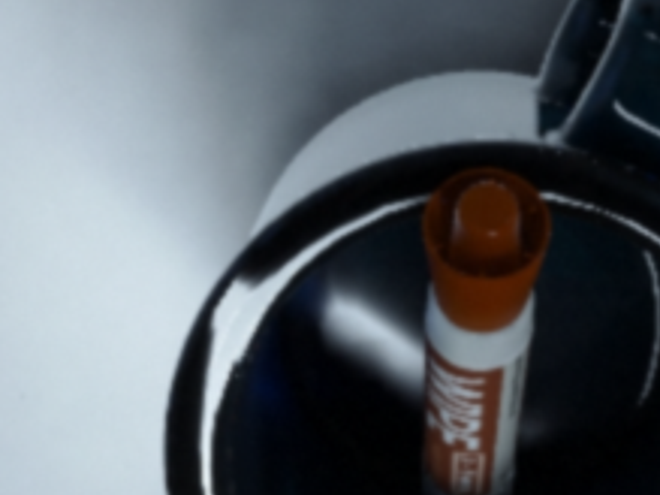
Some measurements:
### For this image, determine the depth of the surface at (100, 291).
roughly 0.383 m

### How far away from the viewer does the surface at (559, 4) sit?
roughly 0.362 m

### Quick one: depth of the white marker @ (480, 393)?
roughly 0.302 m

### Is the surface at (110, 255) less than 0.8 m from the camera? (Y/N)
Y

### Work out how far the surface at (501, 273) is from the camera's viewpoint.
roughly 0.270 m

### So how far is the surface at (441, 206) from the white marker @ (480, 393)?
roughly 0.044 m

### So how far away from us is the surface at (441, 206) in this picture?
roughly 0.271 m

